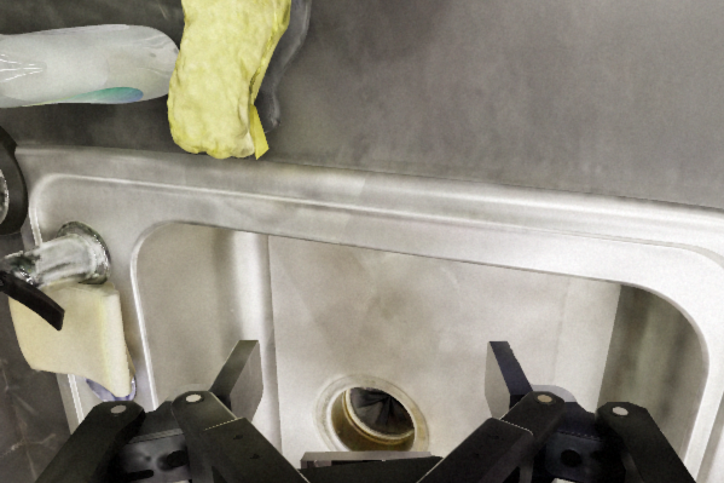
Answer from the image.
Is point (x=127, y=214) at a distance of less than 10 centimetres from the tips of the gripper fingers?
Answer: no
Exercise: find the lateral displacement from the fingertips to the small thin faucet at pixel (x=22, y=291). Roughly is fine. Write numbers in words.
Answer: left by twenty-two centimetres
How far above or below the gripper's pointing line does the yellow sponge at pixel (x=265, y=12) sit in the in-hand camera? Roughly is fine. Write numbers in words.
Answer: up by twelve centimetres
